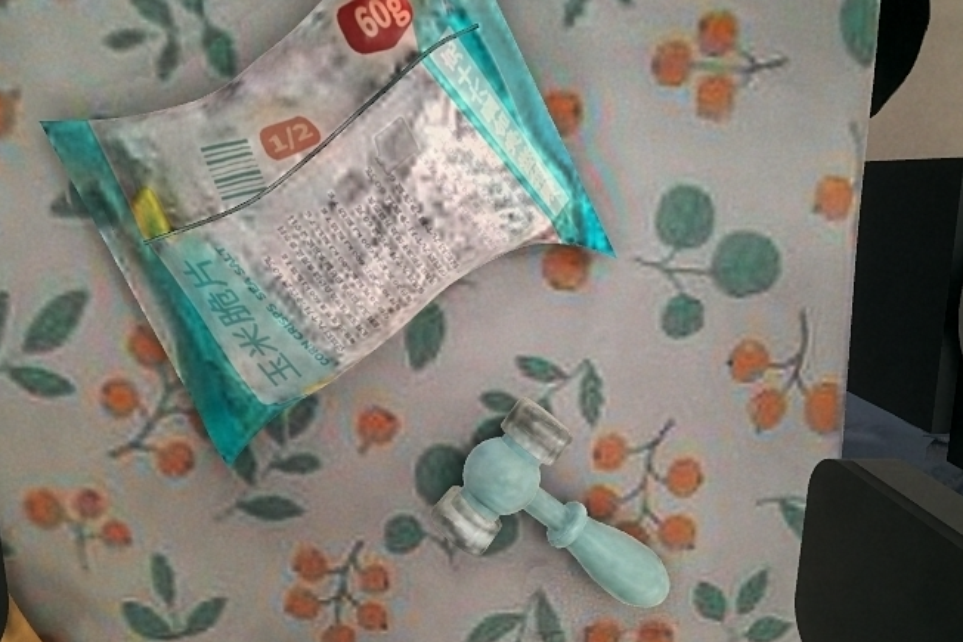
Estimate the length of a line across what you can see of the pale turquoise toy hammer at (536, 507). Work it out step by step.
Actual size ~ 12.5 cm
Edges: (469, 453), (658, 604)
Size in pixels = sqrt((658 - 469)**2 + (604 - 453)**2) = 242 px
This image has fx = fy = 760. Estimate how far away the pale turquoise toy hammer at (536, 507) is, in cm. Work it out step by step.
Distance from the camera = focal length * actual size / size in pixels = 760 * 12.5 / 242 = 39.3 cm
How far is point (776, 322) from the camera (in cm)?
38.0
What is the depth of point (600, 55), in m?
0.352
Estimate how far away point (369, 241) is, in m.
0.325
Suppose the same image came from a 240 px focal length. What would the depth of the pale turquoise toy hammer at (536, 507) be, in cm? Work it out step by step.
Distance from the camera = focal length * actual size / size in pixels = 240 * 12.5 / 242 = 12.4 cm
